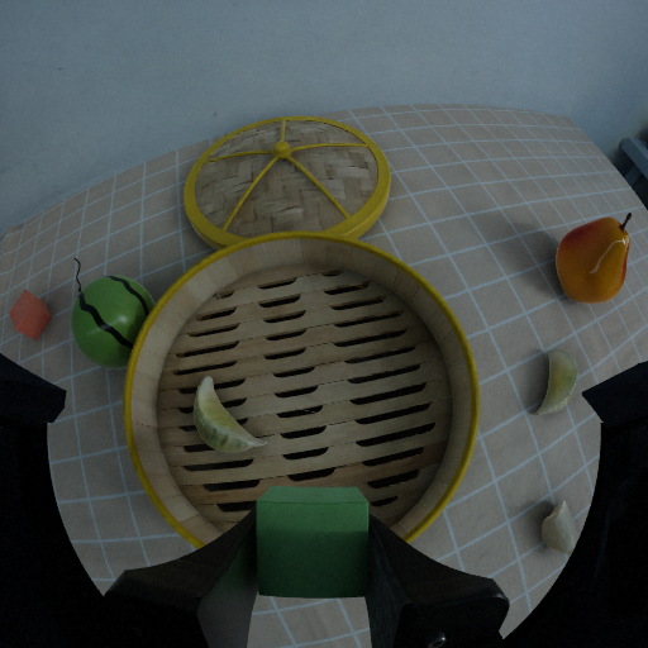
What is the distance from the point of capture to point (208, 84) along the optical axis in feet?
0.938

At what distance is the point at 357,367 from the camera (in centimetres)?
21.1

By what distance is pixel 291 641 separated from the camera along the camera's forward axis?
15.6cm

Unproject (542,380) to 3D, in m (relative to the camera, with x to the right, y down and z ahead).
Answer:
(0.190, 0.049, 0.229)

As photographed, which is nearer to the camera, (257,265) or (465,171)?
(257,265)

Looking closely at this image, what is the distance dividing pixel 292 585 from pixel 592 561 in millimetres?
98

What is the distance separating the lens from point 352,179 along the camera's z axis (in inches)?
11.04

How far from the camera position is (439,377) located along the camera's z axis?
0.206 meters

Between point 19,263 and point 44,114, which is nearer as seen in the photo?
point 44,114

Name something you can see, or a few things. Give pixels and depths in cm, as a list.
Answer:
- green striped watermelon ball [96,320]: 18.0 cm
- orange cube block [29,305]: 22.9 cm
- yellow rimmed bamboo steamer basket [161,460]: 18.3 cm
- white dumpling [565,541]: 15.6 cm
- green cube block [328,563]: 7.7 cm
- green dumpling [215,415]: 18.0 cm

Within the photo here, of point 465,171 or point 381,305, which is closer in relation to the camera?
point 381,305

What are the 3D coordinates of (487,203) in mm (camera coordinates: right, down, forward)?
(180, -133, 300)

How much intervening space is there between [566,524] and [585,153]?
0.557 meters

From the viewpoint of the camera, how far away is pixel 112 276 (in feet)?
0.663

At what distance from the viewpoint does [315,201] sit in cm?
26.8

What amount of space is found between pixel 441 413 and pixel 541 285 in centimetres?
18.0

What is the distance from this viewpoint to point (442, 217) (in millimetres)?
292

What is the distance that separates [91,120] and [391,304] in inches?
16.25
